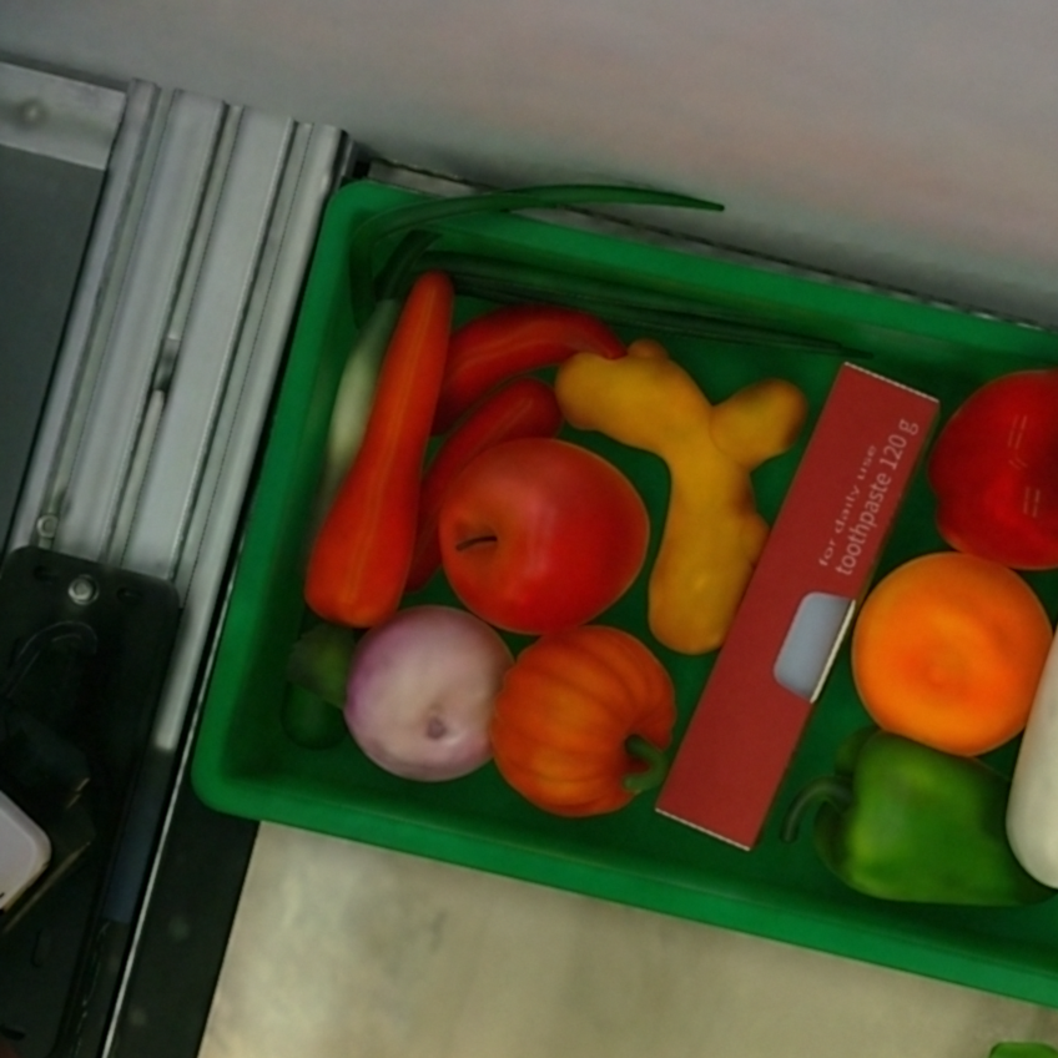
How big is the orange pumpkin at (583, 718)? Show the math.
Real size: about 7.3 cm
Edge pixels: (583, 627), (583, 815)
Size in pixels = 815 - 627 = 188 px
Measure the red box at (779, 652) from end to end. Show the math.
Real size: about 18.7 cm
Edge pixels: (705, 830), (894, 383)
Size in pixels = sqrt((894 - 705)^2 + (830 - 383)^2) = 485 px
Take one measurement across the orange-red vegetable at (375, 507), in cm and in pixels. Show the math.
Real size: about 17.3 cm
Edge pixels: (321, 698), (443, 272)
Size in pixels = sqrt((443 - 321)^2 + (698 - 272)^2) = 443 px
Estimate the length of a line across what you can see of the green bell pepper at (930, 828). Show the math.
Real size: about 5.9 cm
Edge pixels: (905, 900), (957, 753)
Size in pixels = sqrt((957 - 905)^2 + (900 - 753)^2) = 156 px
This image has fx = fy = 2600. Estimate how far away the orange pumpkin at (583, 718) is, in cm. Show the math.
Distance from the camera = focal length * real size / size in pixels = 2600 * 7.3 / 188 = 101.0 cm
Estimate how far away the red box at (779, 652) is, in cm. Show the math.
Distance from the camera = focal length * real size / size in pixels = 2600 * 18.7 / 485 = 100.2 cm
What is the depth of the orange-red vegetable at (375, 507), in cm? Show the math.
Distance from the camera = focal length * real size / size in pixels = 2600 * 17.3 / 443 = 101.5 cm
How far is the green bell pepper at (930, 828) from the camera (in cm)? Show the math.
Distance from the camera = focal length * real size / size in pixels = 2600 * 5.9 / 156 = 98.3 cm
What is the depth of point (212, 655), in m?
1.084
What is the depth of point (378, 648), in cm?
100.2
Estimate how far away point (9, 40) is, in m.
1.070
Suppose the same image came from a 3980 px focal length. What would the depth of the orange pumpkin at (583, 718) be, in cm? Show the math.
Distance from the camera = focal length * real size / size in pixels = 3980 * 7.3 / 188 = 154.5 cm
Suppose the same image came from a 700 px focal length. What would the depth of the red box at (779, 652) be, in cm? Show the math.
Distance from the camera = focal length * real size / size in pixels = 700 * 18.7 / 485 = 27.0 cm
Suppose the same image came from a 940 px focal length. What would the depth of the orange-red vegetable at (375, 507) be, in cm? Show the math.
Distance from the camera = focal length * real size / size in pixels = 940 * 17.3 / 443 = 36.7 cm
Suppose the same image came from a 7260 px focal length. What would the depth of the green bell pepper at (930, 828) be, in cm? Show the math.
Distance from the camera = focal length * real size / size in pixels = 7260 * 5.9 / 156 = 274.6 cm
